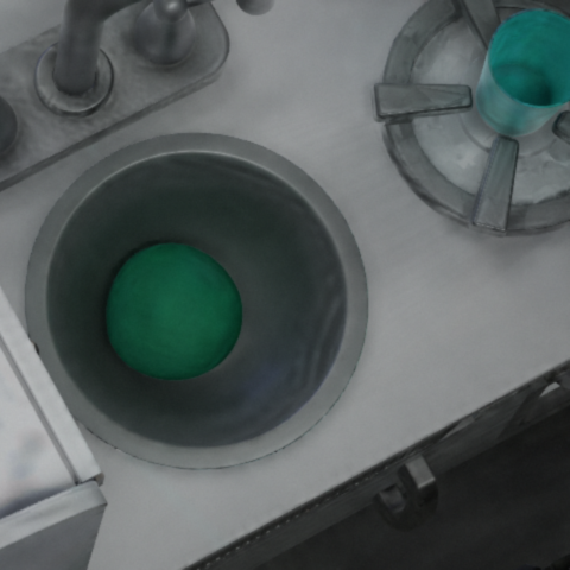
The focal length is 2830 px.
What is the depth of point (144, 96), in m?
1.370
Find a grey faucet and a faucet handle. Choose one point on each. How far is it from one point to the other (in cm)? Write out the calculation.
Grey faucet: pixel (74, 31), depth ≈ 126.7 cm
Faucet handle: pixel (170, 19), depth ≈ 133.0 cm
Difference across the image ≈ 4.4 cm
Depth difference = 133.0 - 126.7 = 6.3 cm
Distance = sqrt(difference across the image^2 + depth difference^2) = sqrt(4.4^2 + 6.3^2) = 7.7 cm
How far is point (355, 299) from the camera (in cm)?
136.7
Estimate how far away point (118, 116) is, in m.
1.367
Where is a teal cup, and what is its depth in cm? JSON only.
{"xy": [536, 63], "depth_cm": 138.1}
